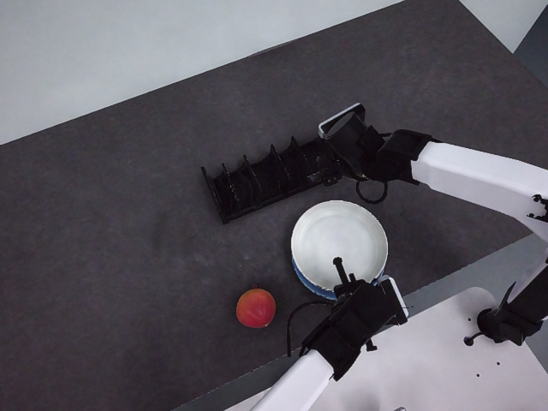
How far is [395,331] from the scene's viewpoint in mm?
752

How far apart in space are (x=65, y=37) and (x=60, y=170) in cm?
32.0

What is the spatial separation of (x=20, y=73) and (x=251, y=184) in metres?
0.58

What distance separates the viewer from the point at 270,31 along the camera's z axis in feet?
3.42

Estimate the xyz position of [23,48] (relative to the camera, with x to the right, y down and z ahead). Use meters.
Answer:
(-0.544, -0.341, 0.803)

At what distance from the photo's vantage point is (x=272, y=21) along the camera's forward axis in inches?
40.15

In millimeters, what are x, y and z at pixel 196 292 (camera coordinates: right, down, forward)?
(-168, 188, 799)

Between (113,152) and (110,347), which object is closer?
(110,347)

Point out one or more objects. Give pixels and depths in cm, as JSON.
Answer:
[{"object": "pomegranate", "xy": [255, 300], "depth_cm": 71.6}, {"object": "black dish rack", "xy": [256, 191], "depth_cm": 88.7}]

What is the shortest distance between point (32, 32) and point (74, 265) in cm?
50.9

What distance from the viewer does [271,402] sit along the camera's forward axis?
0.38 meters

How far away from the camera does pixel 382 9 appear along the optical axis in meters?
1.14

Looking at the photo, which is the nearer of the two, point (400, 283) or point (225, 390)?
point (400, 283)

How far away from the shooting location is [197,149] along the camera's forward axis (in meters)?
0.95

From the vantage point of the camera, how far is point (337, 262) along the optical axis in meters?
0.64

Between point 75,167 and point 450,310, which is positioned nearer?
point 450,310

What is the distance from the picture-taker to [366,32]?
110.6 cm

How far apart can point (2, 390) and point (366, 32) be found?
125.9cm
